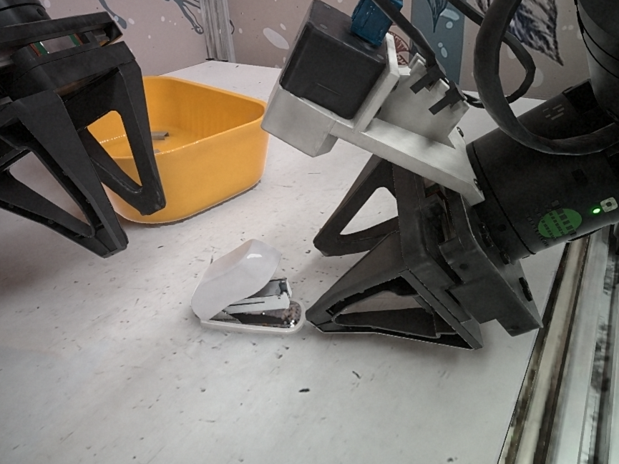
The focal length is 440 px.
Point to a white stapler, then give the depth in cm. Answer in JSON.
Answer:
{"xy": [235, 295], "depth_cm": 23.7}

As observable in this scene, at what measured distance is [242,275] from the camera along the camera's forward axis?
0.229m

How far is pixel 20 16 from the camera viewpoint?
17.9 centimetres

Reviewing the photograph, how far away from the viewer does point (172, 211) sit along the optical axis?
0.343 meters

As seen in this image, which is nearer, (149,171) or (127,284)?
(149,171)

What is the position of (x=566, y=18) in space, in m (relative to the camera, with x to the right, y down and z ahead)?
(0.343, -0.285, 0.579)

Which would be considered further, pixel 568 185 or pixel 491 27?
pixel 568 185

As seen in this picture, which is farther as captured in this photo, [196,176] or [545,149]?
[196,176]

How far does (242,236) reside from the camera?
337mm

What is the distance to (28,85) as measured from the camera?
173mm

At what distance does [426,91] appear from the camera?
0.535ft

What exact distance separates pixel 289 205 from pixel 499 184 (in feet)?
0.726

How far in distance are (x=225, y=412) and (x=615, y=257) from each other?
282 mm

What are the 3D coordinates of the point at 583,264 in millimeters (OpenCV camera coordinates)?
(200, 24, 320)

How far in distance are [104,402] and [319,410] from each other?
0.349 ft

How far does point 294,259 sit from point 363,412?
0.414 ft

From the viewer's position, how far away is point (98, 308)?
275 mm

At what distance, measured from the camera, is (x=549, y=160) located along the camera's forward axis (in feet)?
0.536
